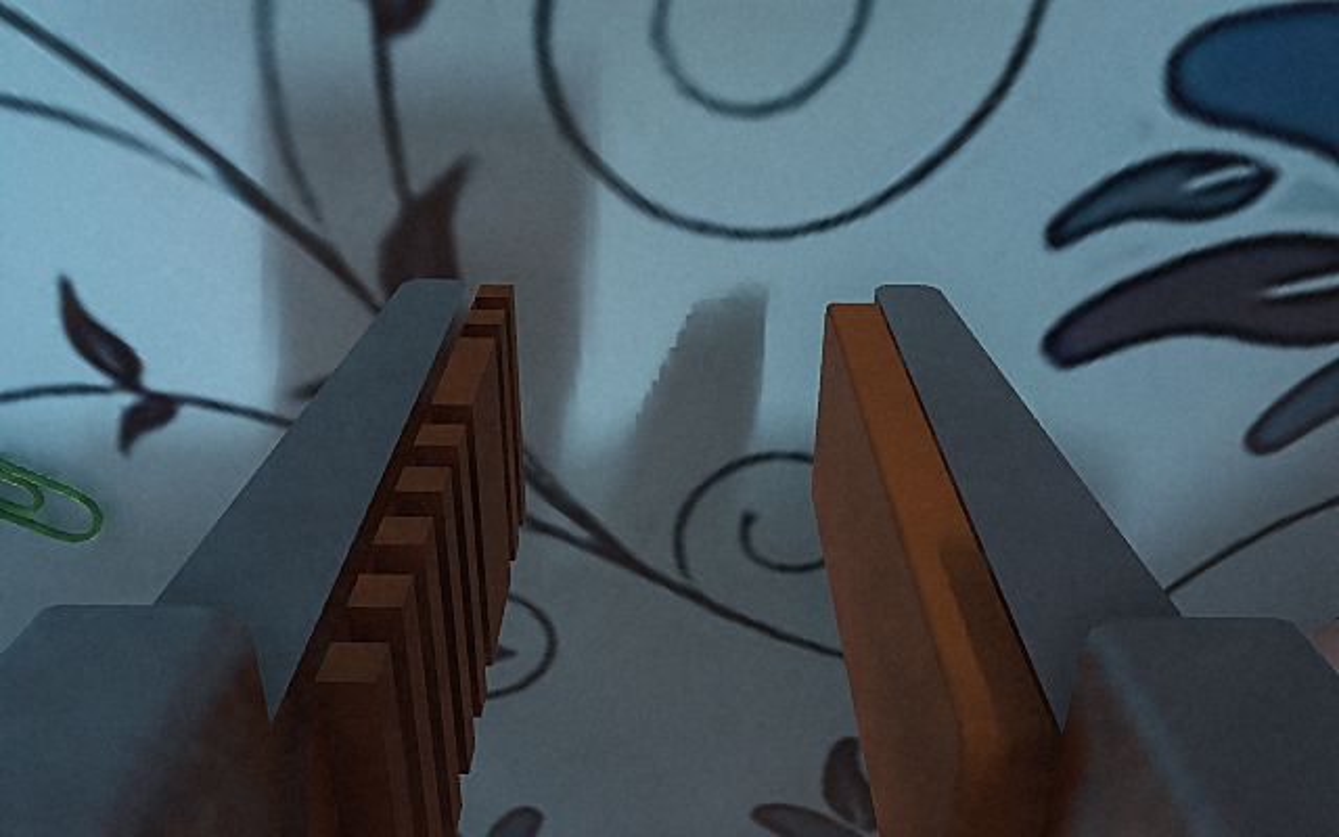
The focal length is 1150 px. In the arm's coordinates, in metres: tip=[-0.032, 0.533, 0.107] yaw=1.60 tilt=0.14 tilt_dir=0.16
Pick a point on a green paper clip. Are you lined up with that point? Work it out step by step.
Green paper clip: at (19, 476)
Spot straight below the gripper: (664, 161)
Offset right in the picture ≈ -0.069 m
Offset up in the picture ≈ -0.035 m
Picture right, in the arm's axes = (cos(yaw), sin(yaw)) = (cos(1.60), sin(1.60)) = (-0.029, 1.000)
Picture up, in the arm's axes = (-sin(yaw), cos(yaw)) = (-1.000, -0.029)
Move = offset right × picture right + offset up × picture up = -0.069 × (-0.029, 1.000) + (-0.035) × (-1.000, -0.029) = (0.037, -0.068) m
New position = tip + move = (-0.032, 0.533) + (0.037, -0.068) = (0.005, 0.465) m
Distance to move = √(0.037² + (-0.068)²) = 0.077 m
Lined up (within 0.02 m)? 0.077 ≥ 0.02, so no
